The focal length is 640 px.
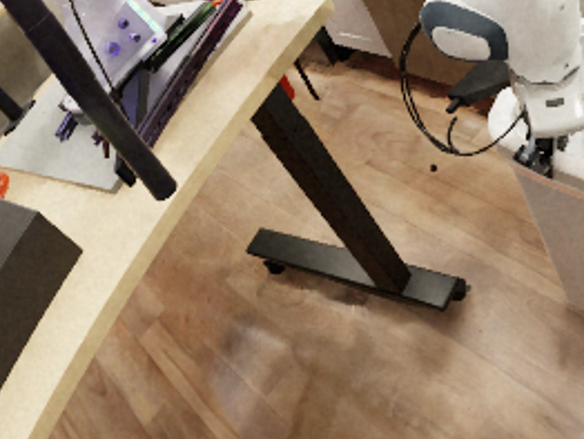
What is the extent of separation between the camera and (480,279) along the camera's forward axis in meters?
1.450

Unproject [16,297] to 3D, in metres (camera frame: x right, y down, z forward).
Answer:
(-0.337, 0.086, 0.727)

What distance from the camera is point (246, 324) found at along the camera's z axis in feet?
5.769

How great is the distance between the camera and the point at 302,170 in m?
1.168

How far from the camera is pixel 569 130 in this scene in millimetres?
650

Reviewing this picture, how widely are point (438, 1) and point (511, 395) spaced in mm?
900

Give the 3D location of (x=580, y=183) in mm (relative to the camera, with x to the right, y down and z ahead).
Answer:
(390, -54, 806)

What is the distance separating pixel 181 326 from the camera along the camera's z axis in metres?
1.893

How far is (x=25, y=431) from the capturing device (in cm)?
65.3

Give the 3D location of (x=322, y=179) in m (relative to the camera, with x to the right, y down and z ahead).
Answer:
(0.055, -0.074, 1.172)

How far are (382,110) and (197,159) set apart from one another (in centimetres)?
132.2

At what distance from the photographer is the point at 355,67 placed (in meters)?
2.234

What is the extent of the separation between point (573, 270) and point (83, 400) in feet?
5.091

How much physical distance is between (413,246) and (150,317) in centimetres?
89.0

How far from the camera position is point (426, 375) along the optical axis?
1.374 meters

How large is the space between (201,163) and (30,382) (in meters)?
0.333

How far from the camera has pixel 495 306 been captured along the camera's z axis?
1386mm
